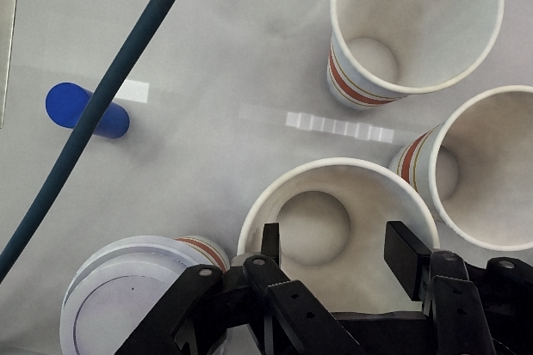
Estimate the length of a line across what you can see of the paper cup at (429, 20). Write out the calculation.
Real size ≈ 8.8 cm
Edge pixels: (330, 20), (501, 20)
Size in the image = 501 - 330 = 171 px
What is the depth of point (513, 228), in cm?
20.4
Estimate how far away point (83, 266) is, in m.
0.18
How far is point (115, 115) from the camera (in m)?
0.26
